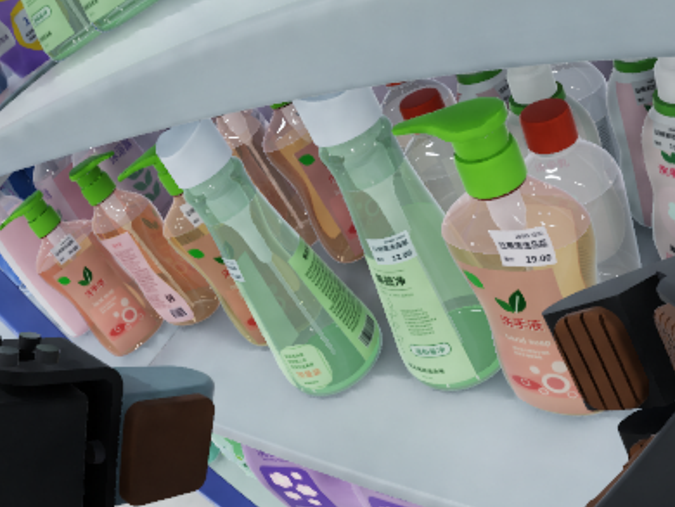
**Which is further into the scene, the green bottle near (302,305) or the surface at (191,497)?**
surface at (191,497)

**Checking: how far is the surface at (556,44) from my camera right now, in centimeters? Just the number.**
11.7

**Checking: how far is the surface at (537,144) from my camera right now, in centimeters? Just the number.**
34.0

**How far off is the surface at (154,402) from whoever took this picture, in centimeters? Just the number.**
10.0

**Answer this for the image: the surface at (312,397) closer to the camera than the surface at (530,374)? Answer yes or no.**
No

**distance from camera to the surface at (577,504), in centimeters? Just the number.**
32.0

